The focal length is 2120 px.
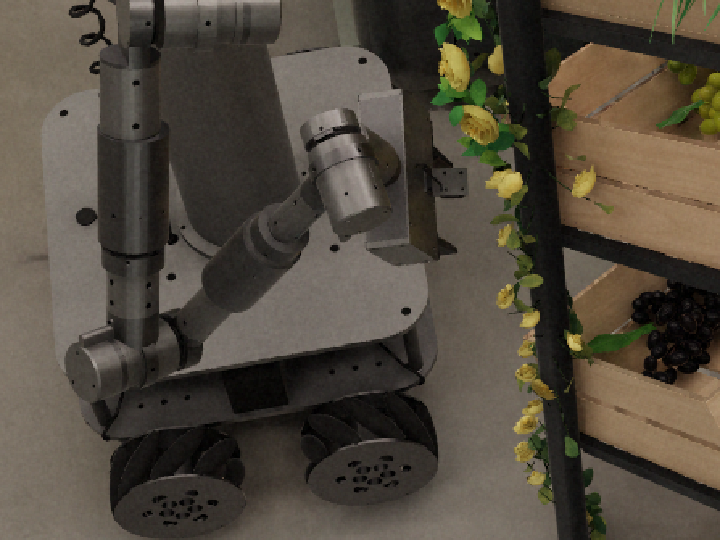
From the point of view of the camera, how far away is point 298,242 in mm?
1908

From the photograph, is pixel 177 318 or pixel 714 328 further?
pixel 714 328

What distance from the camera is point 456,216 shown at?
3.162m

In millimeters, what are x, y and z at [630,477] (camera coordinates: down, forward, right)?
(285, 2893, 371)

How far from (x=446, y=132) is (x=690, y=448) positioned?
109.2 centimetres

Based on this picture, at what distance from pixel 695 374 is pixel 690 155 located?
68.5cm

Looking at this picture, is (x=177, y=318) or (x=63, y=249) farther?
(x=63, y=249)

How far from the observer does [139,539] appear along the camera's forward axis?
9.612ft

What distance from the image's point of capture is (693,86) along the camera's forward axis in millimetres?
2233

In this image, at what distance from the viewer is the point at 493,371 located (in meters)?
3.010

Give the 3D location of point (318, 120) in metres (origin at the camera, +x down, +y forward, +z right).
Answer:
(-0.127, 1.806, -0.036)

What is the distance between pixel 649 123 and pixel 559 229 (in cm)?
15.9

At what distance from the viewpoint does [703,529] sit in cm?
283.9

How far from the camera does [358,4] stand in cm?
309.2

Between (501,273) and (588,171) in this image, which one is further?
(501,273)

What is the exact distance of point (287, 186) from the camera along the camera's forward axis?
2760mm

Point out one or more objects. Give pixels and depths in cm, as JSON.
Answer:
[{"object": "green grapes", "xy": [712, 99], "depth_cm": 214.0}, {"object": "yellow rose garland", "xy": [538, 389], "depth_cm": 243.0}]

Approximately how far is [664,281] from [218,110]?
0.576 m
